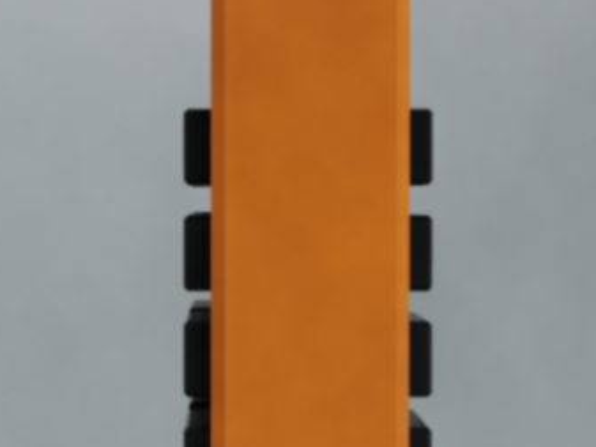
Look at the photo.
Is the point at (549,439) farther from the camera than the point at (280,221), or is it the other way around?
The point at (549,439)
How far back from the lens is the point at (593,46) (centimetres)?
Approximately 27.6 cm
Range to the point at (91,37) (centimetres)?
Approximately 26.8 cm
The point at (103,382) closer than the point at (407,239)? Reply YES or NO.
NO
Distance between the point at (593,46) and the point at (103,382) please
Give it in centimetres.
Approximately 13.1 cm
